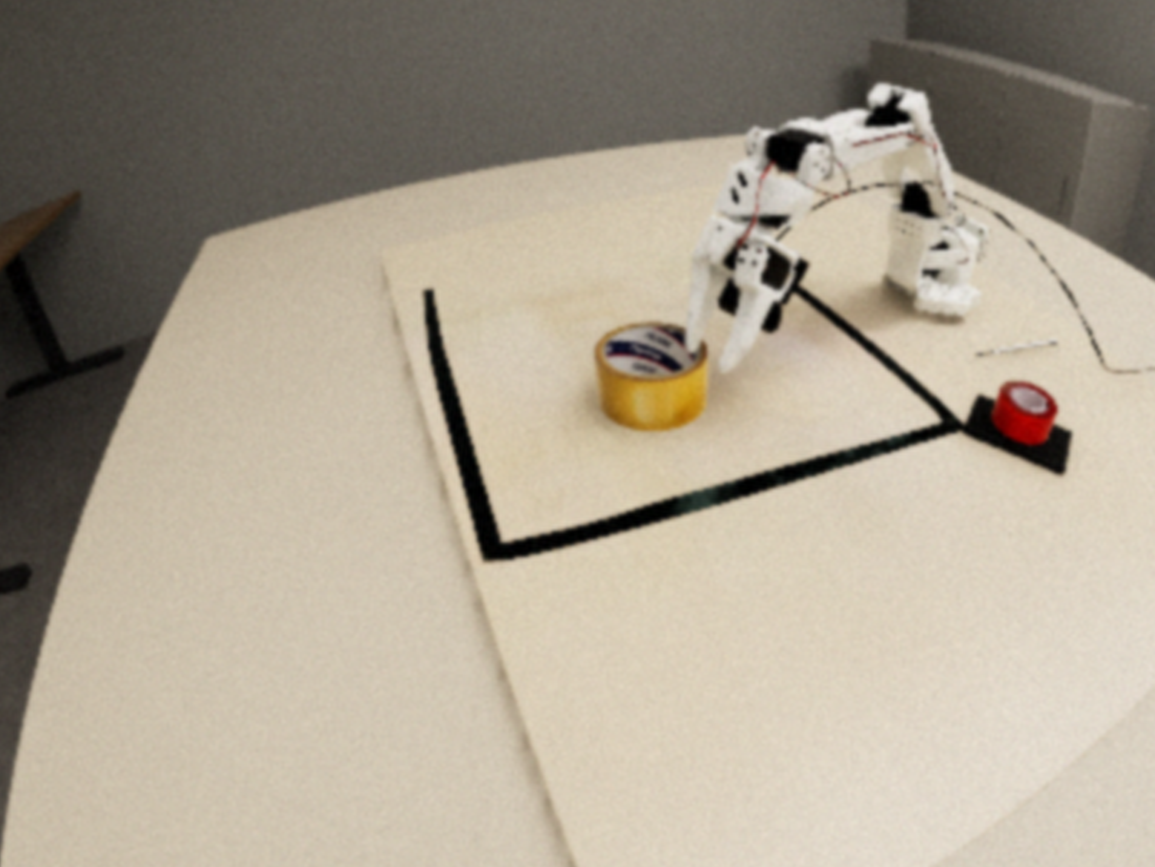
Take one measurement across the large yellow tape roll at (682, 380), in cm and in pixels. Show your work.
Real size: about 8.6 cm
Edges: (595, 376), (706, 376)
Apparent size = 706 - 595 = 111 px
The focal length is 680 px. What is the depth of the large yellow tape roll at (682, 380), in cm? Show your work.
Depth = focal length * real size / apparent size = 680 * 8.6 / 111 = 52.7 cm
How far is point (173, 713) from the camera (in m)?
0.368
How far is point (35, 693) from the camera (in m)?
0.376
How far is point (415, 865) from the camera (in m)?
0.293
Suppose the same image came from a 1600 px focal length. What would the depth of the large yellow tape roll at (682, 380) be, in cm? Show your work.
Depth = focal length * real size / apparent size = 1600 * 8.6 / 111 = 124.0 cm
